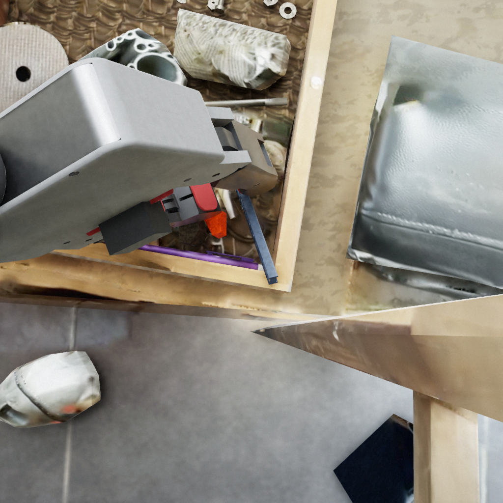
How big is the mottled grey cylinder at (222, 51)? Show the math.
True size ≈ 11.5 cm
Edge pixels: (174, 40), (287, 68)
Size in the image = √((287 − 174)² + (68 − 40)²) = 116 px
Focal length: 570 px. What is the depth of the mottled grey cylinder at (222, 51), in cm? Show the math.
Distance = focal length × true size ÷ size in the image = 570 × 11.5 ÷ 116 = 56.5 cm
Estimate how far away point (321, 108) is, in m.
0.63
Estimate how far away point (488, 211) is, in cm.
52.8
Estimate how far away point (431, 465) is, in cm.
32.1
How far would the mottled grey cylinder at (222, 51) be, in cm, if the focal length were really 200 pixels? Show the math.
Distance = focal length × true size ÷ size in the image = 200 × 11.5 ÷ 116 = 19.8 cm
